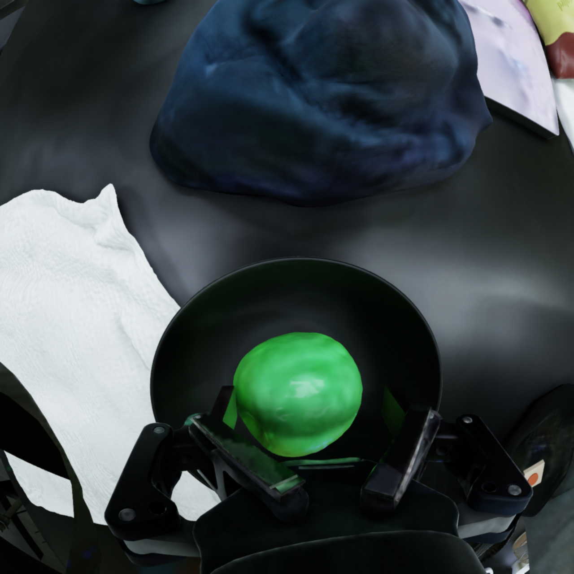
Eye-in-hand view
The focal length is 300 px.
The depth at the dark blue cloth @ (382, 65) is 79 millimetres.
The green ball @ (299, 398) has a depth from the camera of 139 millimetres.
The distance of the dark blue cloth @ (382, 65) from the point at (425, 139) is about 65 millimetres.
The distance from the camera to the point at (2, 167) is 186 millimetres.
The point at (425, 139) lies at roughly 131 millimetres from the camera.
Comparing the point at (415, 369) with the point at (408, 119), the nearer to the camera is the point at (408, 119).
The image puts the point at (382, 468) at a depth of 78 millimetres.
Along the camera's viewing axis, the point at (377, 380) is 199 millimetres out.
